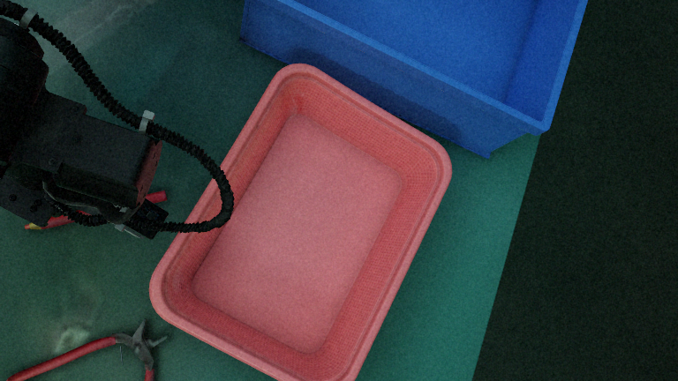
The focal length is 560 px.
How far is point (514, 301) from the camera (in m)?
1.428
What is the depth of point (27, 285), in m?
0.549
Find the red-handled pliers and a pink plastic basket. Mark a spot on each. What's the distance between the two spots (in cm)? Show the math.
Red-handled pliers: pixel (139, 348), depth ≈ 55.3 cm
Pink plastic basket: pixel (327, 286), depth ≈ 61.0 cm
Offset across the image ≈ 19.3 cm
Depth offset = 61.0 - 55.3 = 5.7 cm
Straight-line distance = √(offset across the image² + depth offset²) = √(19.3² + 5.7²) = 20.1 cm
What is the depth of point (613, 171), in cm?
157.5
